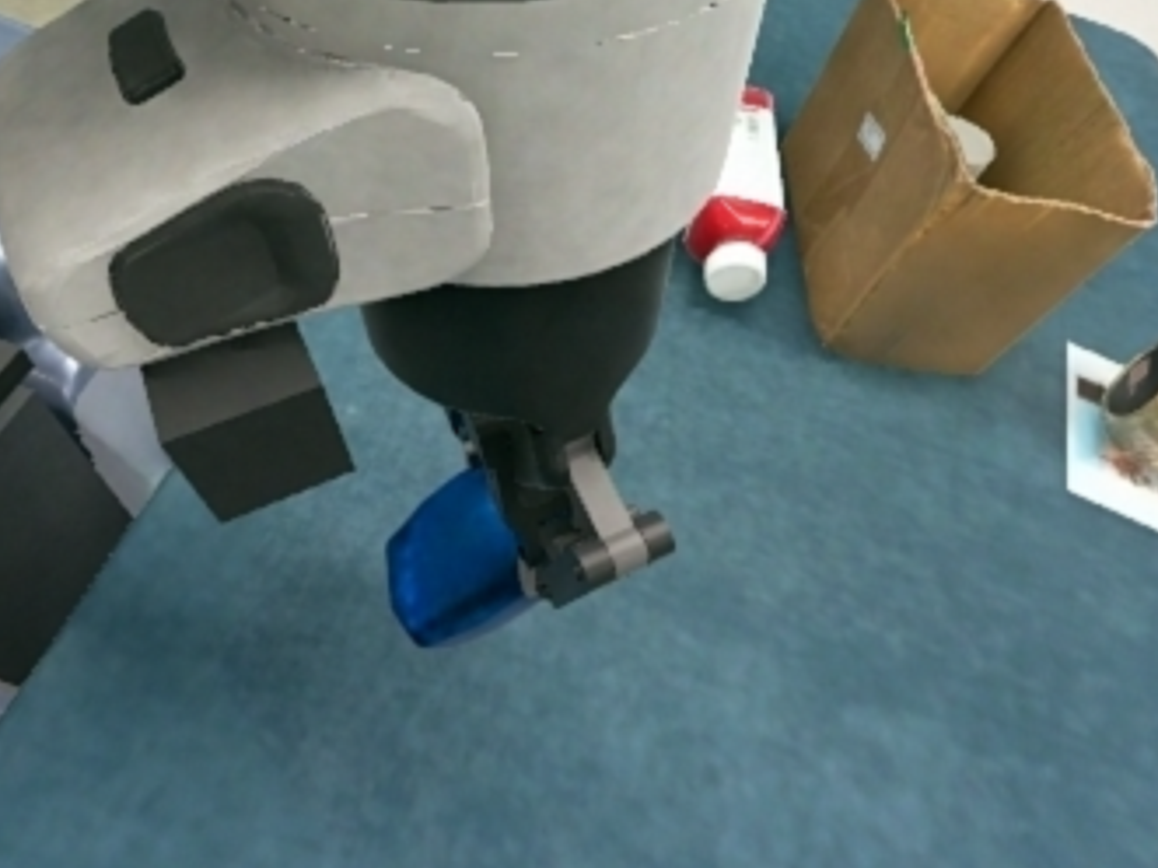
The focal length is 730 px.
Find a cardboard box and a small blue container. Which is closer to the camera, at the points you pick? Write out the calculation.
Cardboard box: at (865, 246), depth ≈ 48.1 cm
Small blue container: at (484, 593), depth ≈ 26.8 cm
Comparison: 26.8 < 48.1
Closer: small blue container
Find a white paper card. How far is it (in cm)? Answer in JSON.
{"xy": [1096, 372], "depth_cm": 56.2}
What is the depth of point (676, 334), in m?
0.517
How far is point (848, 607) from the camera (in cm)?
43.5
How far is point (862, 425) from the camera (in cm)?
50.4
